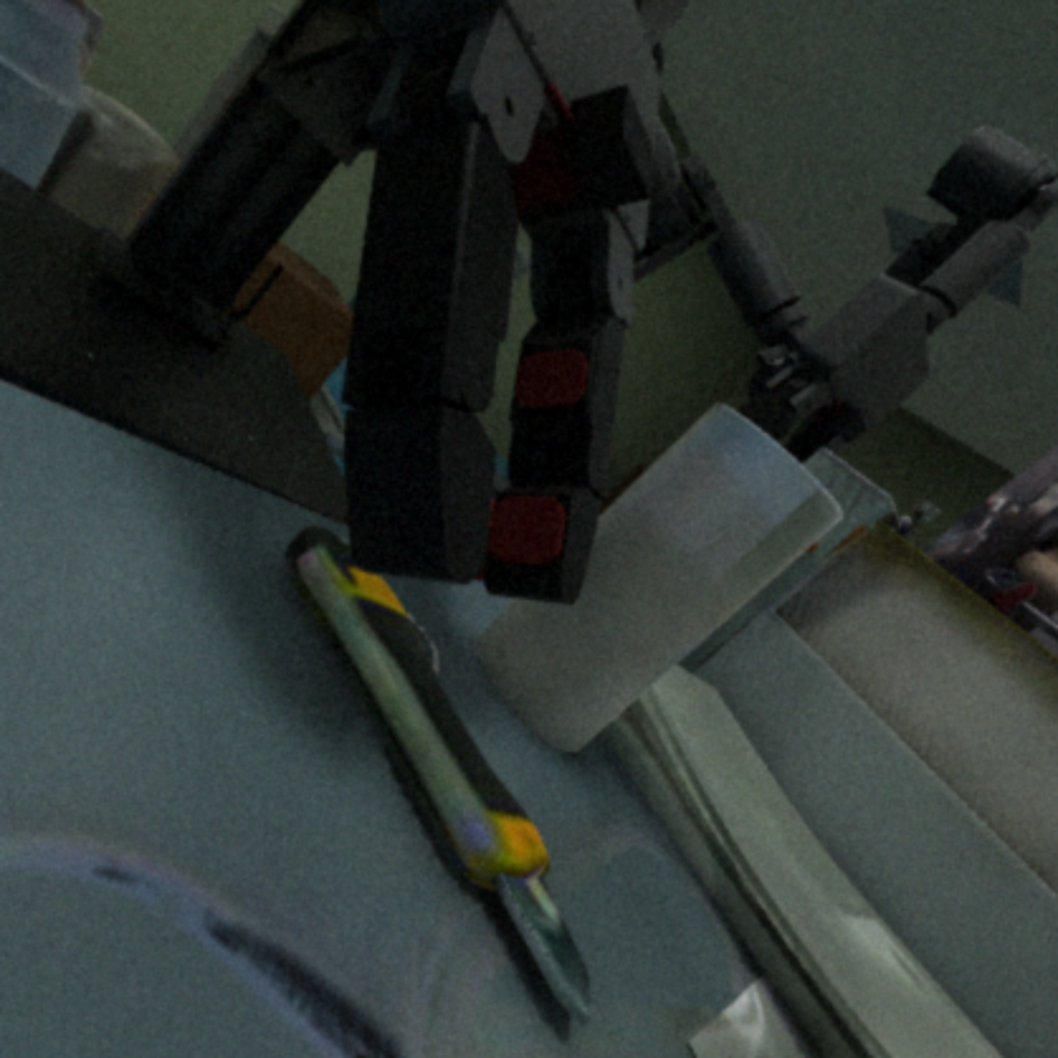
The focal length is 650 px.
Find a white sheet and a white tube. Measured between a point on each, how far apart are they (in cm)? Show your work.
White sheet: pixel (947, 1044), depth ~ 32.6 cm
White tube: pixel (651, 583), depth ~ 30.7 cm
Offset across the image ~ 28.2 cm
Depth offset = 32.6 - 30.7 = 1.9 cm
Straight-line distance = sqrt(offset across the image**2 + depth offset**2) = sqrt(28.2**2 + 1.9**2) = 28.3 cm
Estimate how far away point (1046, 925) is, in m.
0.391
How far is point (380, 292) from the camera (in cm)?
20.7
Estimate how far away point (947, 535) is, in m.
1.060
